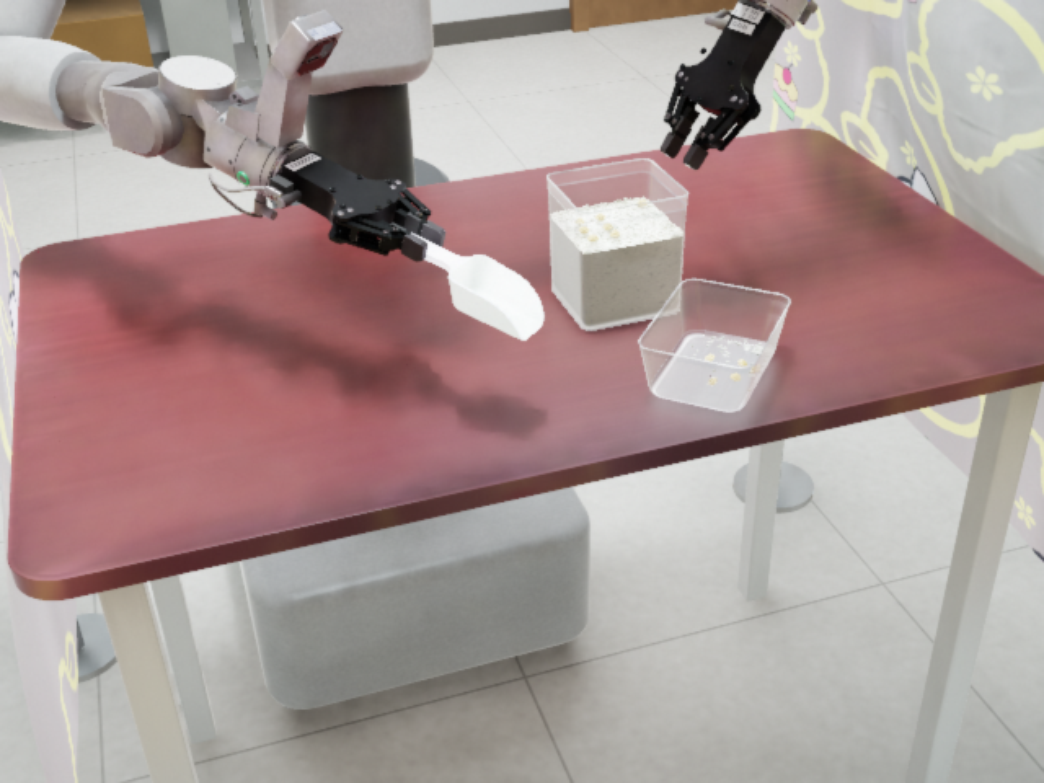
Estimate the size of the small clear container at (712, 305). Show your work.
Actual size ≈ 11.4 cm
Edges: (646, 329), (771, 357)
Apparent size = √((771 − 646)² + (357 − 329)²) = 128 px
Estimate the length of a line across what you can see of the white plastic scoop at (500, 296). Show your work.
Actual size ≈ 10.9 cm
Edges: (426, 259), (543, 318)
Apparent size = √((543 − 426)² + (318 − 259)²) = 131 px
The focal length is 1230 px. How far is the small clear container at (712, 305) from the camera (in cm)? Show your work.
Distance = focal length × actual size / apparent size = 1230 × 11.4 / 128 = 109.5 cm
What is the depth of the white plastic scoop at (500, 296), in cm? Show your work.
Distance = focal length × actual size / apparent size = 1230 × 10.9 / 131 = 102.3 cm
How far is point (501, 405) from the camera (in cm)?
107.8
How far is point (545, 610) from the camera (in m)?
1.73
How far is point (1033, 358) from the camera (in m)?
1.12
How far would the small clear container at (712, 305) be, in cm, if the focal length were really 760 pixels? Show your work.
Distance = focal length × actual size / apparent size = 760 × 11.4 / 128 = 67.7 cm
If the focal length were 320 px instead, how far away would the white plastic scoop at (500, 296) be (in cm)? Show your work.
Distance = focal length × actual size / apparent size = 320 × 10.9 / 131 = 26.6 cm
